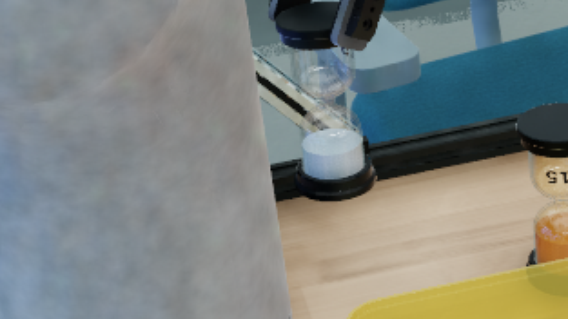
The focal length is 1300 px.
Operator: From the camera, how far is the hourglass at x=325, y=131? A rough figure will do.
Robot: 28in
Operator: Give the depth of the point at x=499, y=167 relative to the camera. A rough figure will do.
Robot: 35in
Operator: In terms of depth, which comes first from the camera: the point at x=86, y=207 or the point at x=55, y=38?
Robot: The point at x=55, y=38
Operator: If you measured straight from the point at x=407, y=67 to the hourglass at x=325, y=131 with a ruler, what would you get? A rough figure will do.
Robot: 19in
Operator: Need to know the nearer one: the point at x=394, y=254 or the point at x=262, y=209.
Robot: The point at x=262, y=209
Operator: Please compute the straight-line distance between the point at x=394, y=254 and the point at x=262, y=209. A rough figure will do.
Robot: 15in
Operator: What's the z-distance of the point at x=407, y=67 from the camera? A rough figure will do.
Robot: 46in
